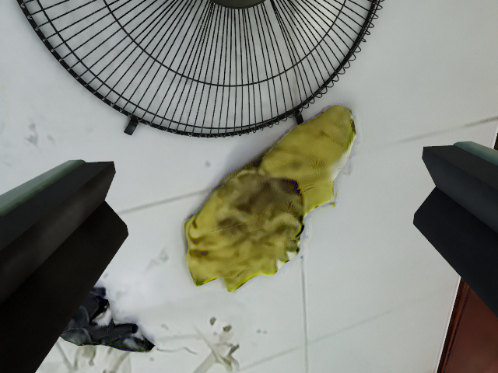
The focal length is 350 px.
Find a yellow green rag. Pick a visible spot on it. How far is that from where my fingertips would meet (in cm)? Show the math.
Where the fingertips would meet: pixel (265, 174), depth ≈ 10.3 cm
Yellow green rag: pixel (247, 232), depth ≈ 51.2 cm
Ahead = object depth - fingertip depth = 51.2 - 10.3 = 40.9 cm
Right of the fingertips ≈ -0.7 cm
Down from the fingertips ≈ 7.2 cm
Straight-line distance = √(ahead² + right² + down²) = √(40.9² + (-0.7)² + 7.2²) = 41.5 cm
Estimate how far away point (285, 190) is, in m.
0.495
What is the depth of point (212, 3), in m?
0.334
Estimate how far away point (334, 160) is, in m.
0.506
